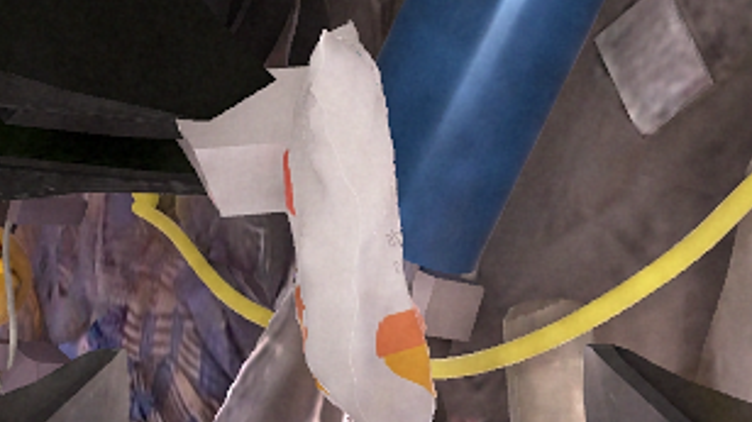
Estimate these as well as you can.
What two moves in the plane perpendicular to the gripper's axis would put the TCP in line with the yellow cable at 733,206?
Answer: right: 101 mm; up: 24 mm
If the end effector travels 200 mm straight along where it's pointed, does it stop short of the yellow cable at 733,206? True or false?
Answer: false
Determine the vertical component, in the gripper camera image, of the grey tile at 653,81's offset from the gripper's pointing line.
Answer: up: 58 mm
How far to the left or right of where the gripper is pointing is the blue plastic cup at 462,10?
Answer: right: 35 mm
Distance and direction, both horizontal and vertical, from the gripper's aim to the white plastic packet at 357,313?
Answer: left: 1 mm; up: 14 mm
